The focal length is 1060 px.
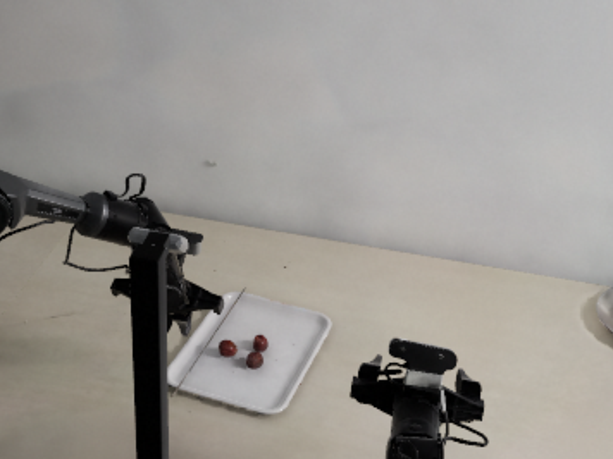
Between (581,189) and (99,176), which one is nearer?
(581,189)

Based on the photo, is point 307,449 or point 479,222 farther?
point 479,222

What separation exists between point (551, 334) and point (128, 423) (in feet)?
2.328

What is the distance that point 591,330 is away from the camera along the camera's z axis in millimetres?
1772

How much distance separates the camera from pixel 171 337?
169.5 centimetres

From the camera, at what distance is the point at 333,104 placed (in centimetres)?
181.4

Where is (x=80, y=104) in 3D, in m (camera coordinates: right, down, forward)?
(-0.406, -0.226, 1.921)

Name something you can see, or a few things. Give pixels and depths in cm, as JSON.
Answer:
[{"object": "white tray", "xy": [255, 317], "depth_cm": 174.5}]

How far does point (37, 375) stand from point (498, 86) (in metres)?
0.858

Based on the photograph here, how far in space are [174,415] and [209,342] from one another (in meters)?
0.156

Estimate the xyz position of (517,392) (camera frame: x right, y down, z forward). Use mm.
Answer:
(325, 252, 1629)

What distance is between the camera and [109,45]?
1.847 metres

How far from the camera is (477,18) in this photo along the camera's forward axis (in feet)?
5.513

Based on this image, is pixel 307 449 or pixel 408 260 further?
pixel 408 260

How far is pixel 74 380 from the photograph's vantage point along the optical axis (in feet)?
5.239

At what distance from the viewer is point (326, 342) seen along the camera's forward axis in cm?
170.6

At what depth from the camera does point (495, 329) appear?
1.761 m

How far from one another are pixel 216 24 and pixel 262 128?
0.653 feet
